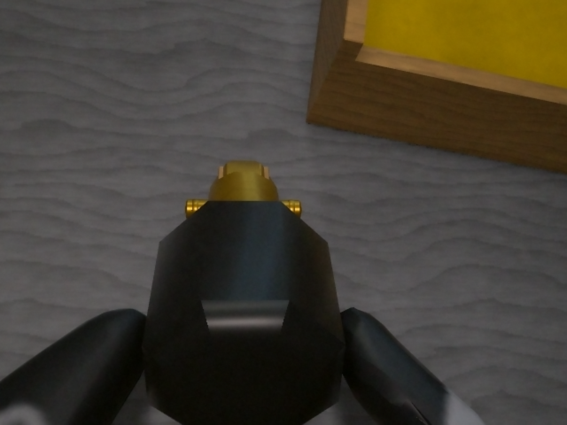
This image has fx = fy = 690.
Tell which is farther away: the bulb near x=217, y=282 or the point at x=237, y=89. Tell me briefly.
Looks like the point at x=237, y=89.
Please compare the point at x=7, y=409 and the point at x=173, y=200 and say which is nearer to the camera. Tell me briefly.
The point at x=7, y=409 is nearer the lens.
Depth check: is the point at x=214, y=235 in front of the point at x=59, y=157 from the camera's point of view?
Yes
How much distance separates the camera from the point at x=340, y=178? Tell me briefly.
It's about 20.4 cm away.
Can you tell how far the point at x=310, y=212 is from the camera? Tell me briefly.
Depth: 19.9 cm.
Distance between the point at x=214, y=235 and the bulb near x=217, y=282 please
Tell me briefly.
Best guess: 1.1 cm.
